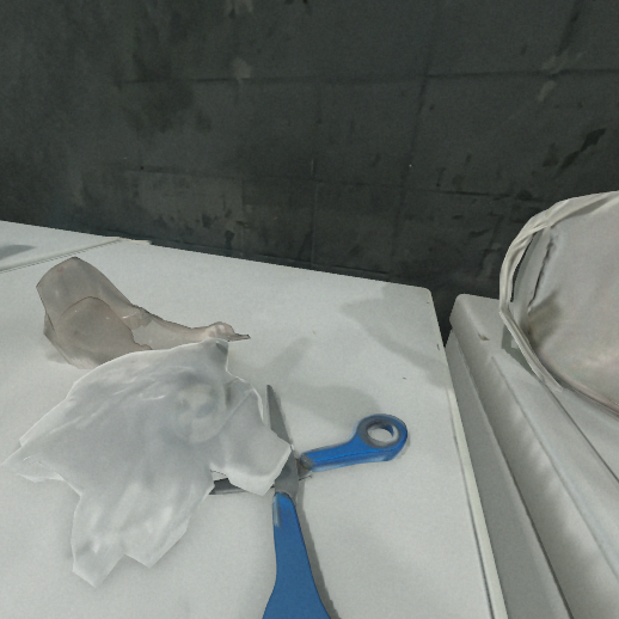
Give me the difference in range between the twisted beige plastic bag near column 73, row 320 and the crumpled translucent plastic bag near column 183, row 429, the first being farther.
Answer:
~8.3 cm
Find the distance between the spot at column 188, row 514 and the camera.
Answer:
~17.1 cm
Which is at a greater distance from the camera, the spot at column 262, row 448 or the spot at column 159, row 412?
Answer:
the spot at column 262, row 448
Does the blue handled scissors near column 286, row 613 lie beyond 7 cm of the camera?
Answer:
yes
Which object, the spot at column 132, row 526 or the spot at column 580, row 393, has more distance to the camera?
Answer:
the spot at column 580, row 393
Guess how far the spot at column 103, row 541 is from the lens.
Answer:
~15.5 cm
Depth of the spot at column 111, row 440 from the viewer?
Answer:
~16.5 cm
